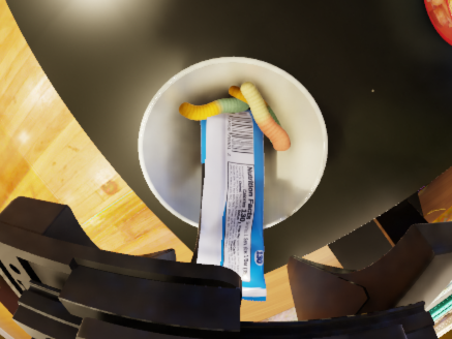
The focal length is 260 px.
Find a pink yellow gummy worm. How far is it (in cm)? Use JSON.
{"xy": [277, 135], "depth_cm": 17.6}
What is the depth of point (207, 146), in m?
0.164
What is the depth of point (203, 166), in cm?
16.4
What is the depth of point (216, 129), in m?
0.168
